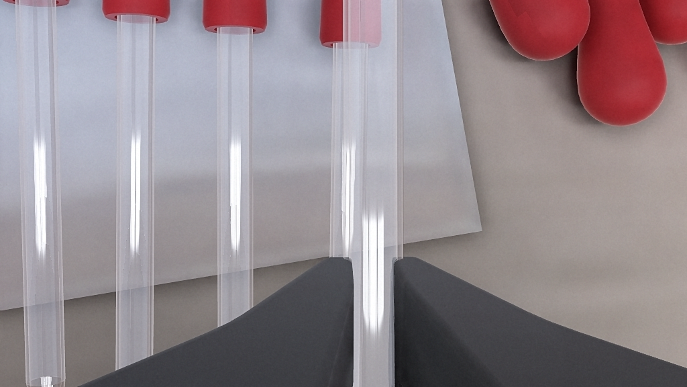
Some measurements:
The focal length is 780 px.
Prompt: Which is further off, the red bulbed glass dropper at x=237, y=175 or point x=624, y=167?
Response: point x=624, y=167

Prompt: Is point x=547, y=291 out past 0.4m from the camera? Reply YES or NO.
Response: NO

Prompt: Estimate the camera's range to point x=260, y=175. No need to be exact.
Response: approximately 0.14m

